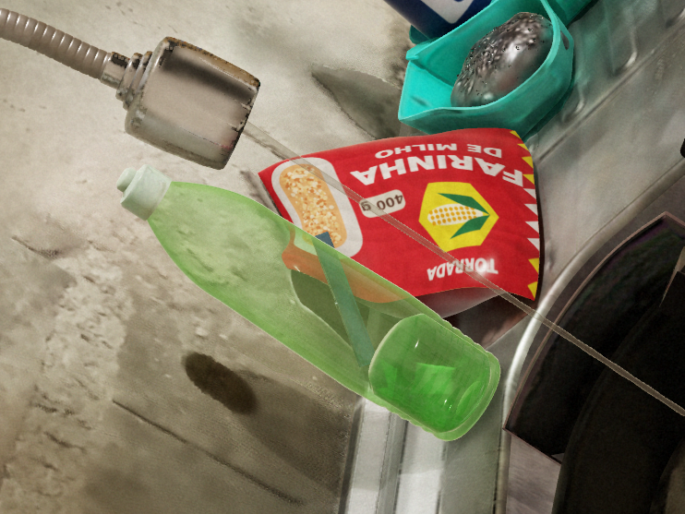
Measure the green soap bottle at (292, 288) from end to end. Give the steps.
Physical size ≈ 24.6 cm
Edges: (116, 183), (487, 406)
Size in pixels = √((487 - 116)² + (406 - 183)²) = 433 px
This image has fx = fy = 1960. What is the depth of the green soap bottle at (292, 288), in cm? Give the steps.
Distance = focal length · physical size / size in pixels = 1960 · 24.6 / 433 = 111.4 cm
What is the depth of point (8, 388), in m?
1.072
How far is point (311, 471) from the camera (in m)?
1.161
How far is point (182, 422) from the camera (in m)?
1.130
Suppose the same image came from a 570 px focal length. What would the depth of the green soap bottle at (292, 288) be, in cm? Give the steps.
Distance = focal length · physical size / size in pixels = 570 · 24.6 / 433 = 32.4 cm
